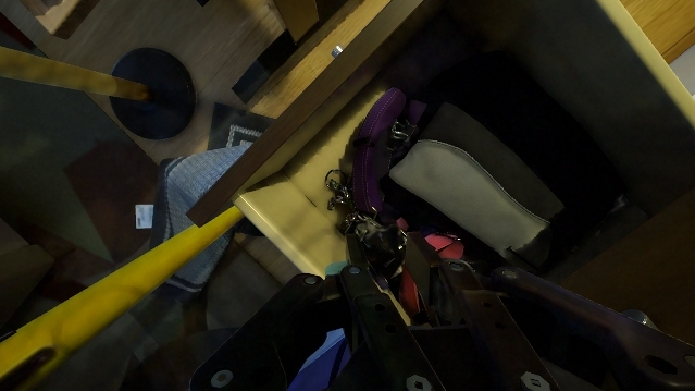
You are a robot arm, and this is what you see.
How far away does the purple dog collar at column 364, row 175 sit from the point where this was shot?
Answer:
I'd estimate 34.1 cm.
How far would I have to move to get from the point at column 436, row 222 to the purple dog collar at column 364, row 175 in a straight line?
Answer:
10.7 cm or so.
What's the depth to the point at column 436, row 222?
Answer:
Estimated at 36.9 cm.
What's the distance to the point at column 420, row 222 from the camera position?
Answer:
Roughly 37.1 cm from the viewpoint.
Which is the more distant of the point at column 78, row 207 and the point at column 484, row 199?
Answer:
the point at column 78, row 207
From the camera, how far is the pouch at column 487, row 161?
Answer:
It's roughly 32.9 cm from the lens.
